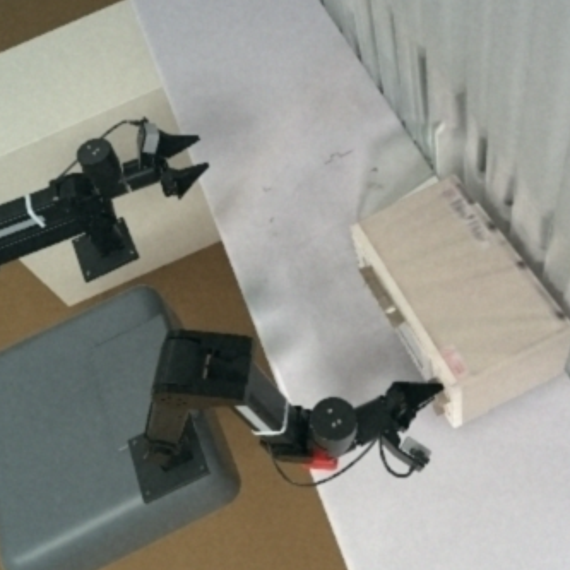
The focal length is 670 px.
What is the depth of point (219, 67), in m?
1.762
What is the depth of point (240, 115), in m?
1.656
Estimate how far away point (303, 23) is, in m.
1.783
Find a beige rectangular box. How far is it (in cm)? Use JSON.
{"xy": [485, 338], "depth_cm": 101.5}
